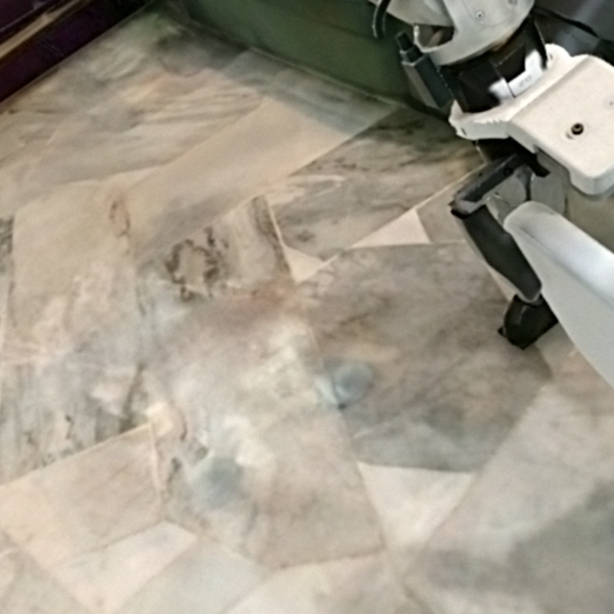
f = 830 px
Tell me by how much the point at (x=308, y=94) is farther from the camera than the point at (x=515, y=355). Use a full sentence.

The camera's distance to the point at (x=308, y=94) is greater than its distance to the point at (x=515, y=355) by 0.75 m.

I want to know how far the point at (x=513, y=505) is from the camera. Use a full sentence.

The point at (x=513, y=505) has a depth from the camera of 1.11 m.

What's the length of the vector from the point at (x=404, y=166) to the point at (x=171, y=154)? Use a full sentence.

The straight-line distance between the point at (x=404, y=166) and the point at (x=171, y=154) is 0.65 m.

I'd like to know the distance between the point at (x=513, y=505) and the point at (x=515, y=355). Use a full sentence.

Taking depth into account, the point at (x=513, y=505) and the point at (x=515, y=355) are 0.26 m apart.

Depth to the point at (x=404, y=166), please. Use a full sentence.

The estimated depth of the point at (x=404, y=166) from the camera is 1.70 m.

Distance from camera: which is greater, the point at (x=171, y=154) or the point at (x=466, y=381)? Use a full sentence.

As for the point at (x=171, y=154) and the point at (x=466, y=381), the farther away is the point at (x=171, y=154).

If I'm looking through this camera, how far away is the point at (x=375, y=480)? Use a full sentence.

The range from the camera to the point at (x=375, y=480) is 1.21 m.

